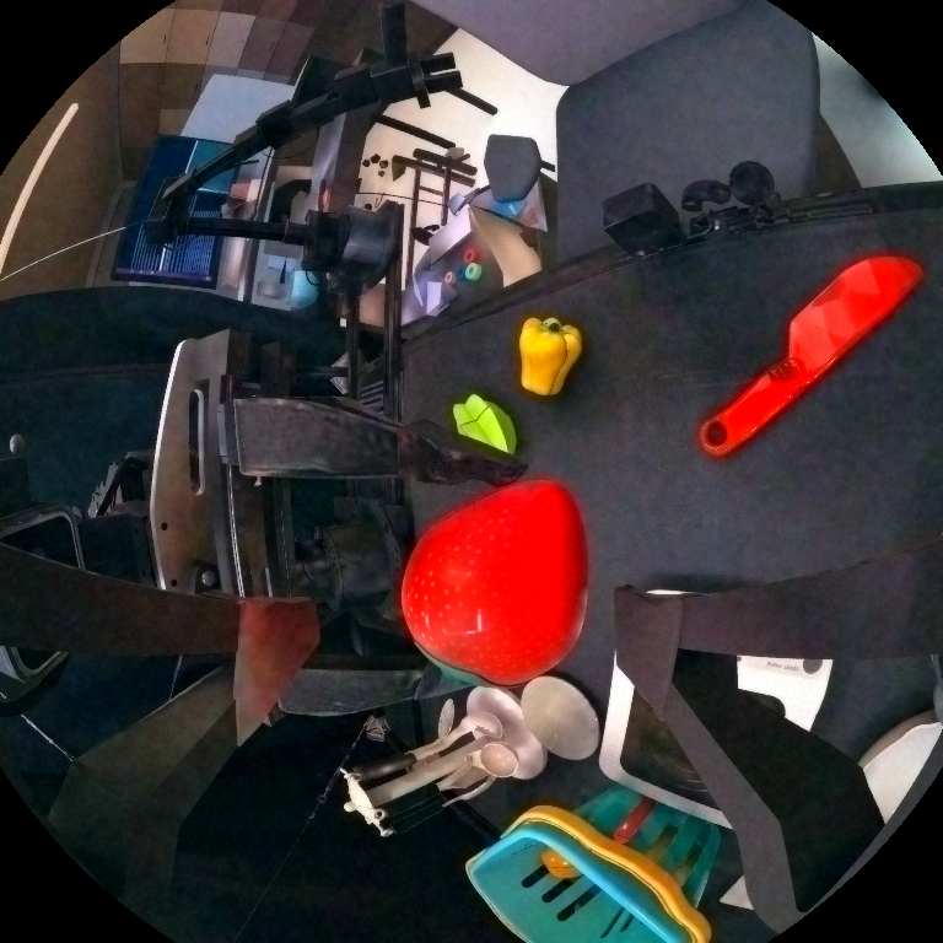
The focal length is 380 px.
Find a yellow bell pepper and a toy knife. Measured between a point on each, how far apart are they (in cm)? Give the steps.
Yellow bell pepper: pixel (549, 356), depth ≈ 26.8 cm
Toy knife: pixel (826, 316), depth ≈ 14.3 cm
Offset in the image plane ≈ 15.3 cm
Depth offset = 26.8 − 14.3 = 12.5 cm
Total distance = √(offset in the image plane² + depth offset²) = √(15.3² + 12.5²) = 19.8 cm
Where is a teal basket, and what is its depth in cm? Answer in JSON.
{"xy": [506, 876], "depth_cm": 25.0}
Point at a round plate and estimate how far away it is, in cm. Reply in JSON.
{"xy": [560, 702], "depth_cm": 32.3}
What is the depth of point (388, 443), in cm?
9.3
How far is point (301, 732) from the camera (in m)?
0.60
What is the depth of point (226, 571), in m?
0.11
